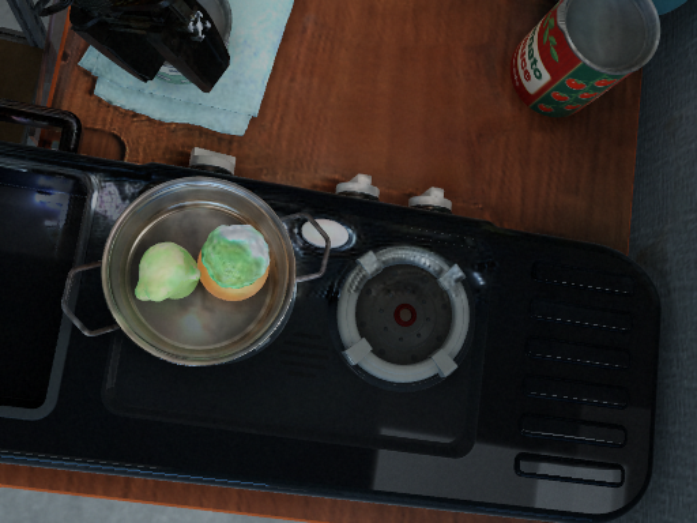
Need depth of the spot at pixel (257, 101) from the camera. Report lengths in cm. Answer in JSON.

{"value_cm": 49.8}

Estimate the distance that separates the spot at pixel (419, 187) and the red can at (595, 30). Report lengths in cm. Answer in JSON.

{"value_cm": 14.6}

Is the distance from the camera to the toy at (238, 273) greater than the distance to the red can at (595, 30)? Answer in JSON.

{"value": false}

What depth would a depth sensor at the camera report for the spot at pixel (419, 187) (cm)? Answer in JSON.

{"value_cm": 51.5}

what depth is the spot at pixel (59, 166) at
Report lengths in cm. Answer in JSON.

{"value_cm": 43.0}

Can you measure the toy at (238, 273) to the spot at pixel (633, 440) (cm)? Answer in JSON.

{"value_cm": 27.0}

